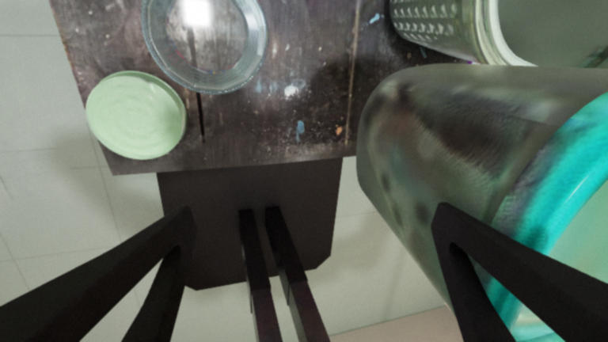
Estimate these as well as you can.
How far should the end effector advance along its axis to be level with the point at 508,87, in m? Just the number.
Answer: 0.026
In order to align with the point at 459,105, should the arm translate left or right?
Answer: right
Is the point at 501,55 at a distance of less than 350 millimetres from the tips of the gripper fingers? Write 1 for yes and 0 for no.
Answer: 1
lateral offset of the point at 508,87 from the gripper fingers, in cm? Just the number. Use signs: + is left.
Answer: -7.4
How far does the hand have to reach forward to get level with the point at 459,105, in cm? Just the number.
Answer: 3.1
